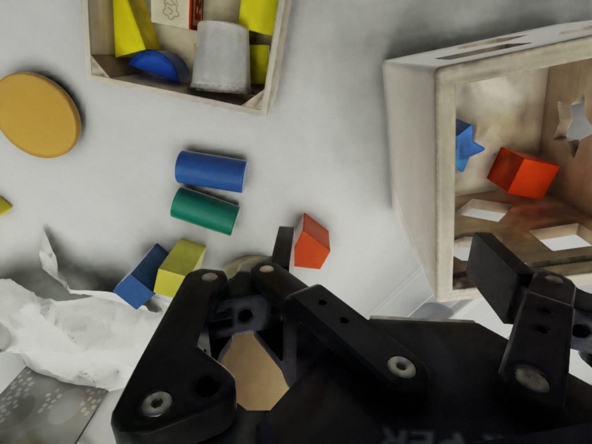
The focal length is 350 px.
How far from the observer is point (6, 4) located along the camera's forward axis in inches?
11.26

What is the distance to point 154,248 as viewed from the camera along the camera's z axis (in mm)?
366

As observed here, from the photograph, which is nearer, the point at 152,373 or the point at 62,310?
the point at 152,373

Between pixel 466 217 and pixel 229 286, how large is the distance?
24.1cm

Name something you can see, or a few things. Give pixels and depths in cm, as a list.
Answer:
- blue cylinder (215, 172): 30.9 cm
- red block (508, 164): 29.2 cm
- green cylinder (218, 222): 32.9 cm
- blue half-round block (167, 70): 26.9 cm
- small white container (219, 48): 24.1 cm
- orange round disc (44, 103): 29.8 cm

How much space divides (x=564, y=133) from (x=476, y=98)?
7.5cm

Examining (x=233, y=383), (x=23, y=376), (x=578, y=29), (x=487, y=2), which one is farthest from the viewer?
(x=23, y=376)

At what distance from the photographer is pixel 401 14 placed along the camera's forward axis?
276 mm

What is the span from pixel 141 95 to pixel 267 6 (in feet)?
0.46

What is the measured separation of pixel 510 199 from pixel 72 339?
44.3cm

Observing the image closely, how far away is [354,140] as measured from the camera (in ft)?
1.05

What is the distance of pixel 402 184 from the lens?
28.0cm

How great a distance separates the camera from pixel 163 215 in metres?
0.36

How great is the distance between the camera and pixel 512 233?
257 millimetres

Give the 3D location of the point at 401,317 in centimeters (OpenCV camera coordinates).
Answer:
(3.0, 2.8, 10.0)

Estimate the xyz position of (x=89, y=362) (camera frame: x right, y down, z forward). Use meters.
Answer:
(-0.226, 0.153, 0.380)

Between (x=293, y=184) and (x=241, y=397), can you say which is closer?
(x=241, y=397)

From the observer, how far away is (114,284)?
0.40 meters
